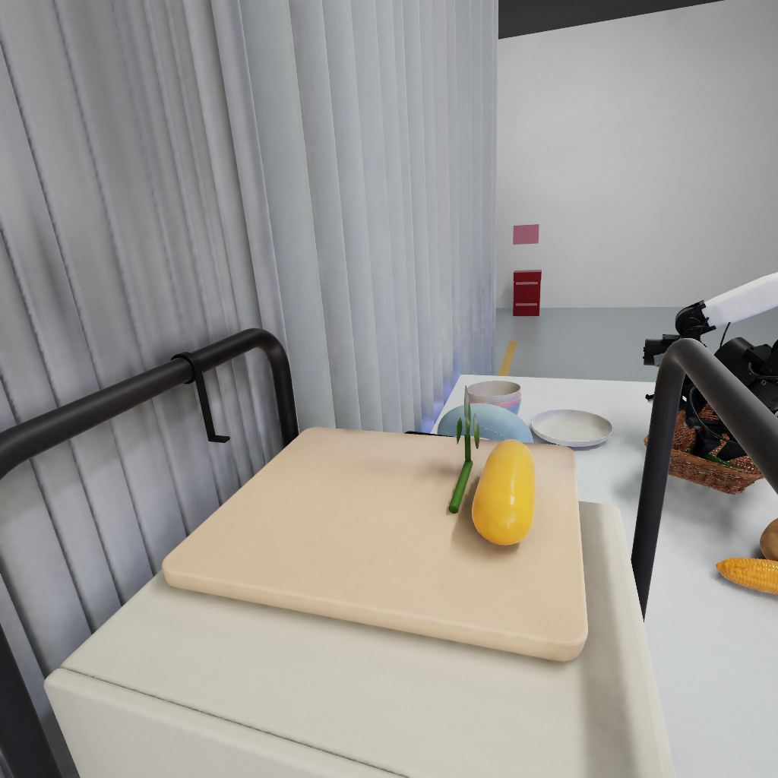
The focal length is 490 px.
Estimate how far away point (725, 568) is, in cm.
72.1
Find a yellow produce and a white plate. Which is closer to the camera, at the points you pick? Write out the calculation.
Yellow produce: at (511, 496), depth ~ 31.4 cm
White plate: at (569, 431), depth ~ 123.2 cm
Compare the depths: 31.4 < 123.2
Closer to the camera: yellow produce
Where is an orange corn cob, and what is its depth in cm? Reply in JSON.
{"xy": [751, 570], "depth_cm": 70.1}
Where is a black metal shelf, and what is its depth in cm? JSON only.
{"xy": [747, 421], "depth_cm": 22.7}
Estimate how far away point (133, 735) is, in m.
0.26
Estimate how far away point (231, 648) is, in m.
0.28
